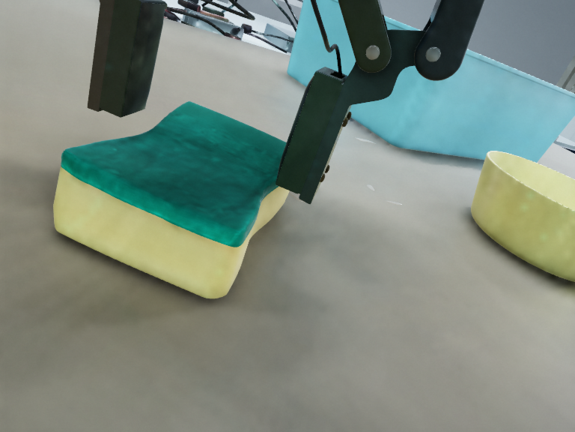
Judging by eye, the point at column 54, row 397 is 10.4 cm from the camera.
Judging by eye, the point at column 527, row 424 is 15.2 cm from the camera.
Judging by eye, the yellow bowl @ column 524, row 209 is 27.1 cm from the camera.
Judging by eye, the point at column 186, row 40 is 53.9 cm from the camera.
Judging by eye, the point at column 153, row 94 is 32.1 cm from the camera.
